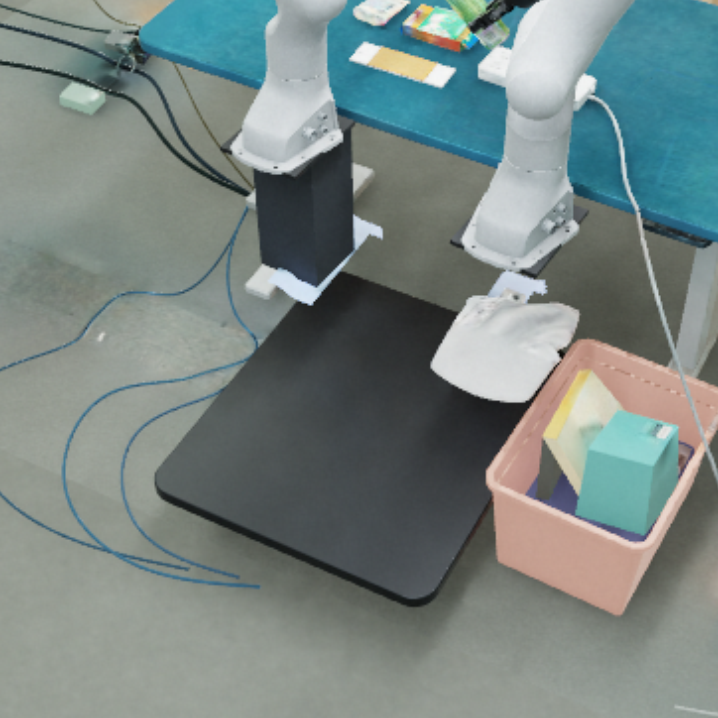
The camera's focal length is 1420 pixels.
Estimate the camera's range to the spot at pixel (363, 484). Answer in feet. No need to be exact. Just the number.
9
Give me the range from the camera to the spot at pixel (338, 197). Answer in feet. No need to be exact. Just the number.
9
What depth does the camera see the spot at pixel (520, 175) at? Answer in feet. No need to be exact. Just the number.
8
